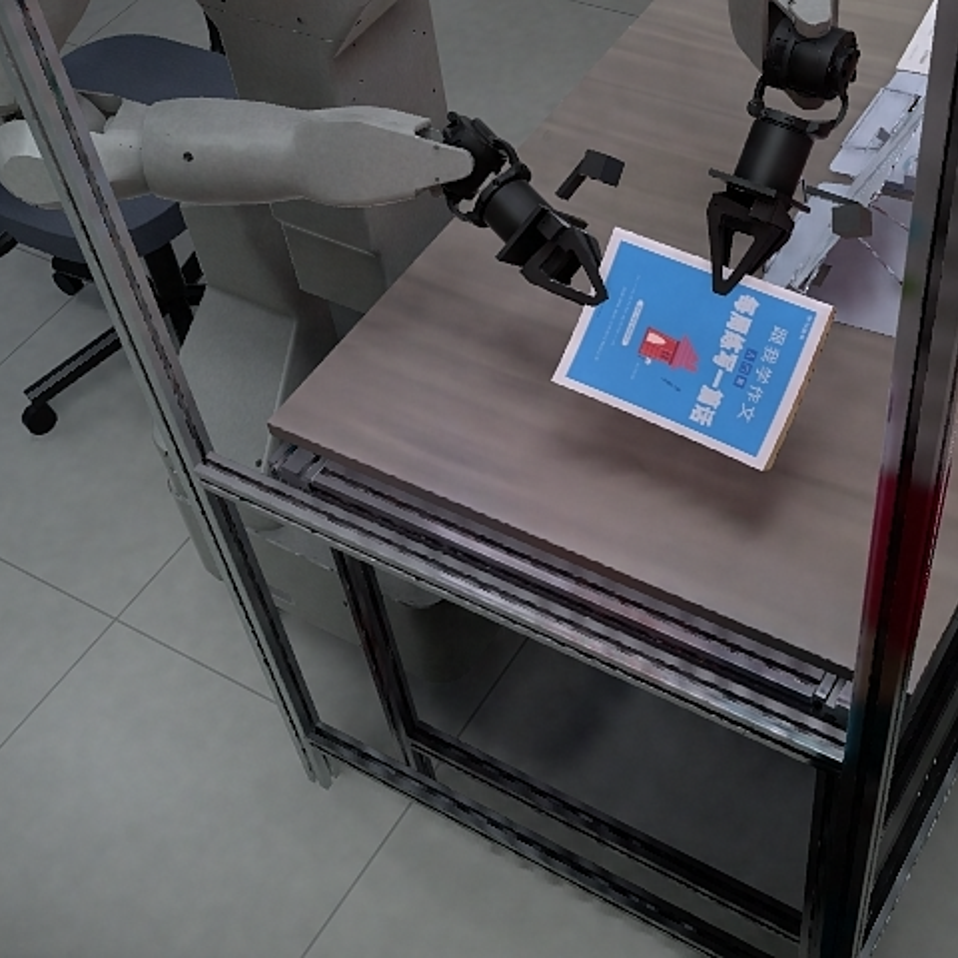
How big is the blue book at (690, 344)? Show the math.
Real span ≈ 21.5 cm
Edge pixels: (596, 305), (804, 391)
Span in pixels = √((804 - 596)² + (391 - 305)²) = 225 px
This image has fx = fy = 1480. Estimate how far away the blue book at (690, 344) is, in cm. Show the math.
Distance from the camera = focal length × real span / span in pixels = 1480 × 21.5 / 225 = 141.4 cm
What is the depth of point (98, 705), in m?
2.24
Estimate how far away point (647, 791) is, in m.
2.04
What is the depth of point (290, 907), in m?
1.99
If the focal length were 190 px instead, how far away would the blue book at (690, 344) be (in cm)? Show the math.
Distance from the camera = focal length × real span / span in pixels = 190 × 21.5 / 225 = 18.2 cm
